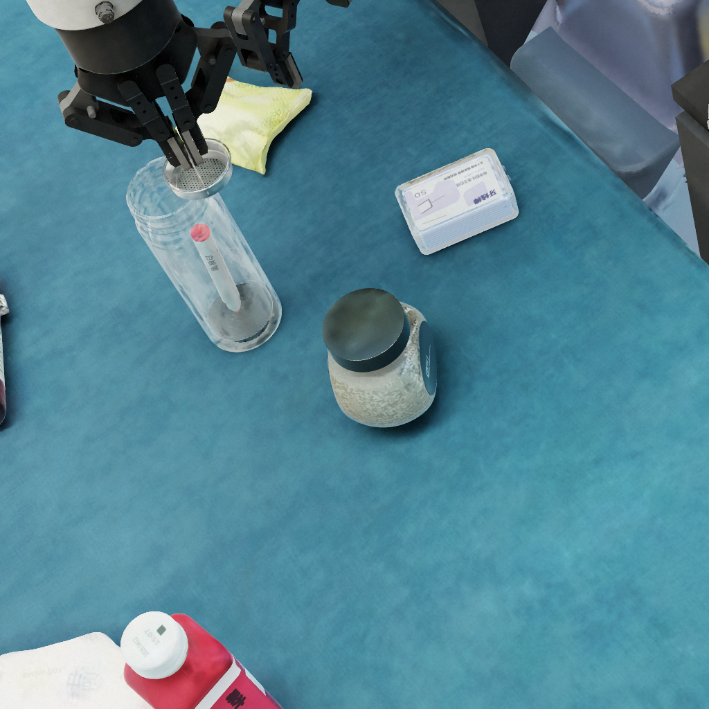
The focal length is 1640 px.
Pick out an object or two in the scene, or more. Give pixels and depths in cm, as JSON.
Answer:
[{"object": "plastic box", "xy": [455, 187], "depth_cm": 134.4}, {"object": "spice jar", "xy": [413, 372], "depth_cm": 122.1}, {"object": "clear bottle", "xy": [210, 239], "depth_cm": 123.5}]

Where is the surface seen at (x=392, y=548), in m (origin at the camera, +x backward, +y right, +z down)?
(-1.224, 0.028, 0.145)

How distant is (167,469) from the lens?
1.32m

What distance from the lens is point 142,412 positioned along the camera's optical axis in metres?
1.35

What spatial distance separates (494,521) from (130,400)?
33.6cm

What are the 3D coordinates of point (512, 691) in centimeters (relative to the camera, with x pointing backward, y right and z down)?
(-114.1, 10.9, 23.4)

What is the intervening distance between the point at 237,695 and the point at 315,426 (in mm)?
274

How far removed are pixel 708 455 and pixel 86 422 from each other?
509 mm

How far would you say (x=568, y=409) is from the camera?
1244mm

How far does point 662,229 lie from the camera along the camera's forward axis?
130.5cm

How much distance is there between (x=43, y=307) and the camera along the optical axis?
1.44m

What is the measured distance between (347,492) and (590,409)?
0.20m

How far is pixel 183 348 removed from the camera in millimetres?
1376

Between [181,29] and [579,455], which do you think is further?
[579,455]

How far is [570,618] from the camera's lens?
3.795 ft

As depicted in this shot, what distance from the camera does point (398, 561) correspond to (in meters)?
1.22

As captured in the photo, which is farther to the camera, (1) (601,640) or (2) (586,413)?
(2) (586,413)

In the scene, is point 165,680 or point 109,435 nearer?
point 165,680
